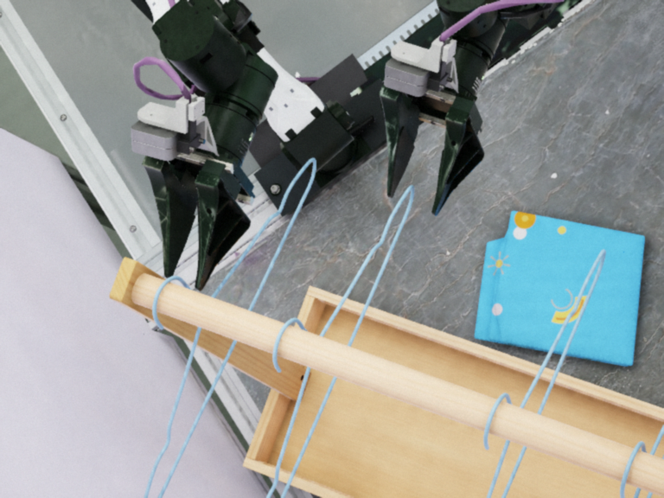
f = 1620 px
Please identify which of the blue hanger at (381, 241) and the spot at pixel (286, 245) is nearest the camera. blue hanger at (381, 241)
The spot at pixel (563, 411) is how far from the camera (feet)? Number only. 6
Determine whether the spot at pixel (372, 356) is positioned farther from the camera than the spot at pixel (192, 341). no
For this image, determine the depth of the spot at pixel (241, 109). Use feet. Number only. 5
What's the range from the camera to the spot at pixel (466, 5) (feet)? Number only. 5
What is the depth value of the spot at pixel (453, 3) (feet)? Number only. 5
